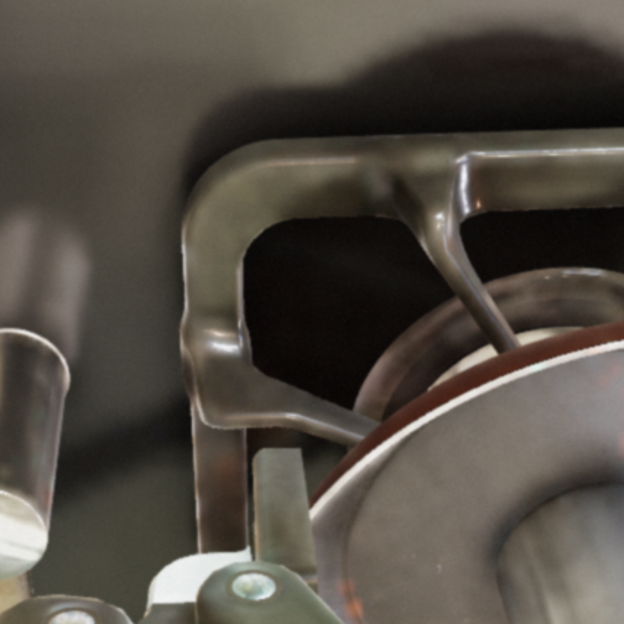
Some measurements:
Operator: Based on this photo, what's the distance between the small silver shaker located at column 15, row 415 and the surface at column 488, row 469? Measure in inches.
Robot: approximately 5.1 inches
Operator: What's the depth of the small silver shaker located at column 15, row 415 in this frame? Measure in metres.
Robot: approximately 0.320 metres
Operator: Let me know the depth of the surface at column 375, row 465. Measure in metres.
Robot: approximately 0.316 metres
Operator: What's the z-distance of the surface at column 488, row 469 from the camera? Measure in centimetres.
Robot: approximately 32.4 centimetres
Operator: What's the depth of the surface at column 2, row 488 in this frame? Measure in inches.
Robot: approximately 11.6 inches
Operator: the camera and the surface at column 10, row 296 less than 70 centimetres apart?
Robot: yes
